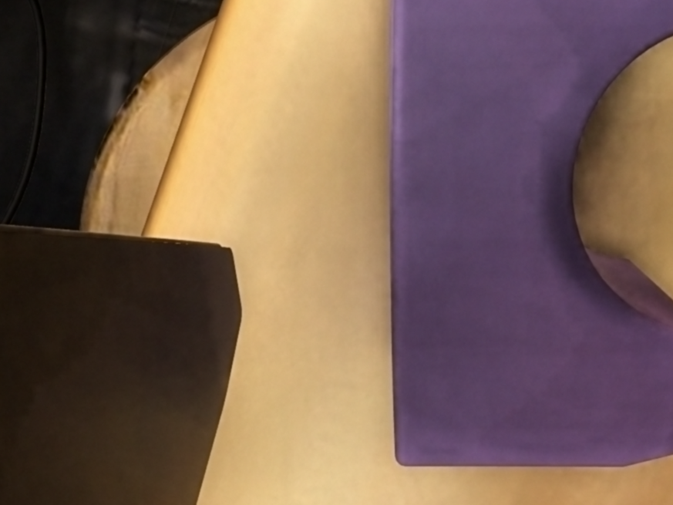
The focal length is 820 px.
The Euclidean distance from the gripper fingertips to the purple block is 2.5 cm.
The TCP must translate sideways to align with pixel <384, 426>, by 1.8 cm to the left.
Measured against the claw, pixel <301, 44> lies left.
